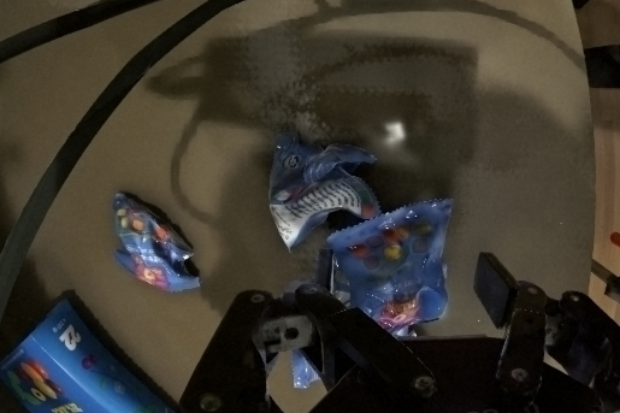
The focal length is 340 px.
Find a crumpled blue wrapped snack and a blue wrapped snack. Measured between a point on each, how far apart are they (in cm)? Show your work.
Crumpled blue wrapped snack: at (328, 187), depth: about 16.6 cm
Blue wrapped snack: at (397, 291), depth: about 16.4 cm
Gap in the image plane: about 6.2 cm
Depth gap = 16.6 - 16.4 = 0.2 cm
Distance = sqrt(gap in the image plane^2 + depth gap^2) = sqrt(6.2^2 + 0.2^2) = 6.2 cm
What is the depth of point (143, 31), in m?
0.146
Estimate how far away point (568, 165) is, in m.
0.181
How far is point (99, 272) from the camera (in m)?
0.208
